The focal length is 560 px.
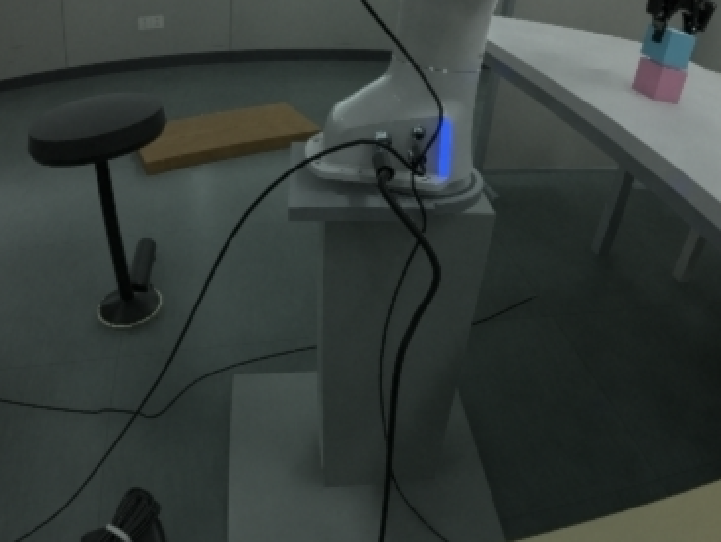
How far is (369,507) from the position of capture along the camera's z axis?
990 mm

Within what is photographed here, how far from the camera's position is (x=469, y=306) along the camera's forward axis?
2.627 ft

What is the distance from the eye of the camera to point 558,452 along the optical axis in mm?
1136

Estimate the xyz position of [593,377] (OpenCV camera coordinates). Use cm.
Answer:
(60.5, 27.0, 134.2)

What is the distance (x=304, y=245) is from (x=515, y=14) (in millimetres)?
1113

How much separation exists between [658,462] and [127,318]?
1385 mm

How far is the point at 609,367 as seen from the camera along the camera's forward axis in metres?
1.377

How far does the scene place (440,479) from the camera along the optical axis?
3.440 ft

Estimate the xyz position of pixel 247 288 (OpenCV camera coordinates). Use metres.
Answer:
(-0.324, 0.046, 1.578)

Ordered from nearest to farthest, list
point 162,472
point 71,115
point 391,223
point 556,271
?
1. point 391,223
2. point 162,472
3. point 71,115
4. point 556,271

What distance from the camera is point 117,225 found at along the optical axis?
52.01 inches

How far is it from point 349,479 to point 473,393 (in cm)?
41.0

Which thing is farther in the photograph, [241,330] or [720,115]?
[241,330]

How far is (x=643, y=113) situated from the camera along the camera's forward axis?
2.365 feet

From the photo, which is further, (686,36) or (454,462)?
(454,462)

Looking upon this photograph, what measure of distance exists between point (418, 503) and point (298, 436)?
290mm

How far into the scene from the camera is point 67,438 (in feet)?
3.612

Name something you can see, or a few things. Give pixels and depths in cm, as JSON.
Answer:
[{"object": "cable hank", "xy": [123, 525], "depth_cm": 82.5}, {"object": "pink cube", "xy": [653, 81], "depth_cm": 80.2}]
